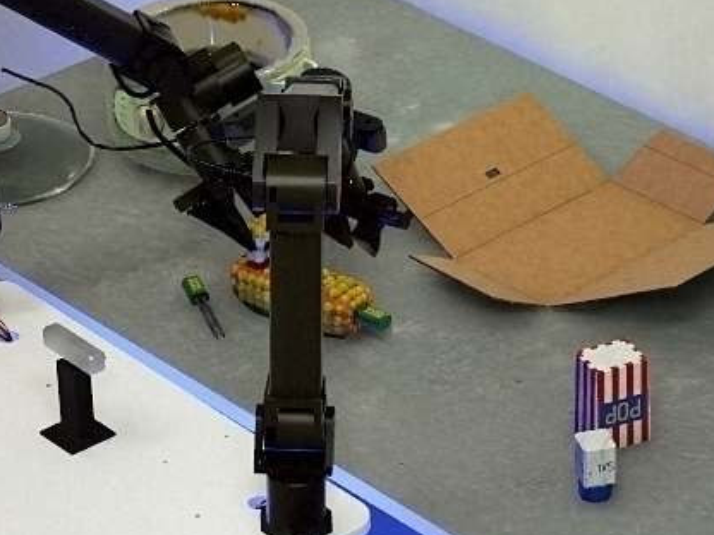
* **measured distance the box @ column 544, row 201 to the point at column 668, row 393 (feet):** 1.4
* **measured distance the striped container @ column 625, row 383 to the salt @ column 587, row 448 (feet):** 0.4
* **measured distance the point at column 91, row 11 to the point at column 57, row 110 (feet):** 2.0
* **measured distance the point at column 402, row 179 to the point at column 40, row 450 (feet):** 2.0
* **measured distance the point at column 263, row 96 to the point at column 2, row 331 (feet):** 2.1
